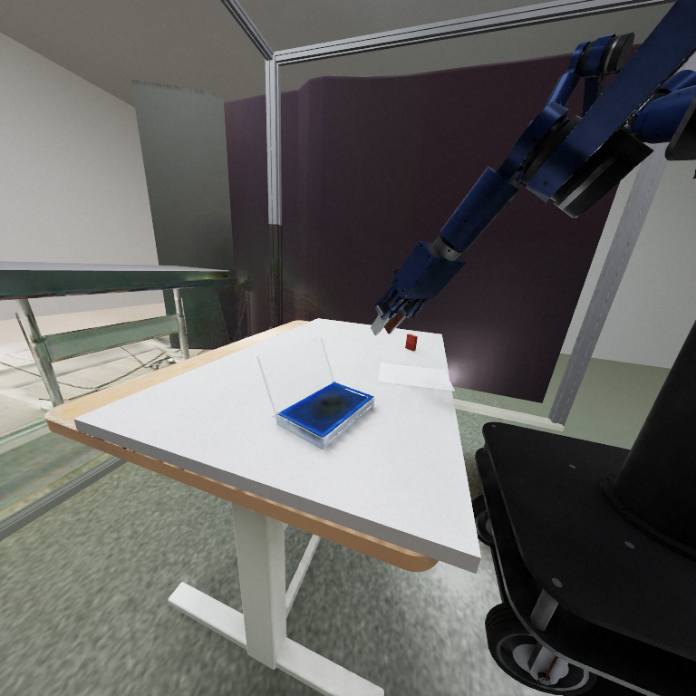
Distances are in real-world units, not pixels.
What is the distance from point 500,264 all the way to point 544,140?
5.037 ft

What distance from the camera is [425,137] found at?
150.5 centimetres

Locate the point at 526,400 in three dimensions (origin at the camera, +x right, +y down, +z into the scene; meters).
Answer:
(1.238, 0.360, 1.732)

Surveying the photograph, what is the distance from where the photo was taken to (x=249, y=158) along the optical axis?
1.878 m

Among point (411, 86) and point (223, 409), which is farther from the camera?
point (411, 86)

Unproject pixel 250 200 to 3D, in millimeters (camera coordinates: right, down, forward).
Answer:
(-765, -1157, 1967)

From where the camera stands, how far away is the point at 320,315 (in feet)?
6.416

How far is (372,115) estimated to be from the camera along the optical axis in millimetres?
1539

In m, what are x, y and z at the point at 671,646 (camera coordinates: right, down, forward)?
(0.409, 0.378, 0.317)

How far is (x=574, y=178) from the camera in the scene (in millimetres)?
254

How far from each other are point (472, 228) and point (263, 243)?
2.014 m

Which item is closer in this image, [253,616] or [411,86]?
[253,616]

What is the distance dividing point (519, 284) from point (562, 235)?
1.051ft

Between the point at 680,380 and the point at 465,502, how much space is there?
502 mm

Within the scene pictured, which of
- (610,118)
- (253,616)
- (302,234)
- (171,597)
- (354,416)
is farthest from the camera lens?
(302,234)

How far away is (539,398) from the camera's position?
170.4cm

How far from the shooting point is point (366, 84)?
1503 mm

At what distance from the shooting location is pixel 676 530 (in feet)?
1.432

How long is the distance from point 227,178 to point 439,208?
5.221 feet

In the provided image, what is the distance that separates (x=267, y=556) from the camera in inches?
16.33

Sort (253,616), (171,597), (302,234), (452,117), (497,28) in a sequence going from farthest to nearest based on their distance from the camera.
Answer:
(302,234), (452,117), (497,28), (171,597), (253,616)

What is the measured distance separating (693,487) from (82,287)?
73.76 inches

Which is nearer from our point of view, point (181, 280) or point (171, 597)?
point (171, 597)
